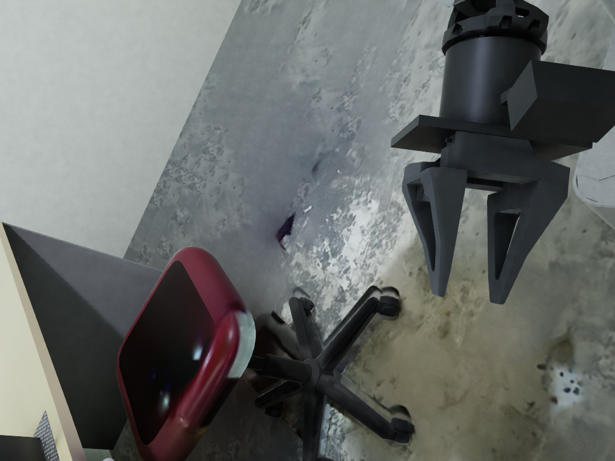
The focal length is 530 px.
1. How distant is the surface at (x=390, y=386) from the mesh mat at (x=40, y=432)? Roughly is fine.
Approximately 0.8 m.
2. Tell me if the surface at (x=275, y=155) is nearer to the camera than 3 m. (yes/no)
Yes.
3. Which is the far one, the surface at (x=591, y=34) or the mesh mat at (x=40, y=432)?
The surface at (x=591, y=34).
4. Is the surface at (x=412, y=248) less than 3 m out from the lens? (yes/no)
Yes.
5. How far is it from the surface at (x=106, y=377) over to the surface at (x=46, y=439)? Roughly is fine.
Approximately 1.3 m.
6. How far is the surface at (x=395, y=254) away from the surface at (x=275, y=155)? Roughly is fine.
Approximately 0.7 m.
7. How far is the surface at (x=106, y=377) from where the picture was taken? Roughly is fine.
Approximately 2.0 m.
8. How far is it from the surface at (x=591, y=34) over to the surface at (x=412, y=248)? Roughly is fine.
Approximately 0.6 m.
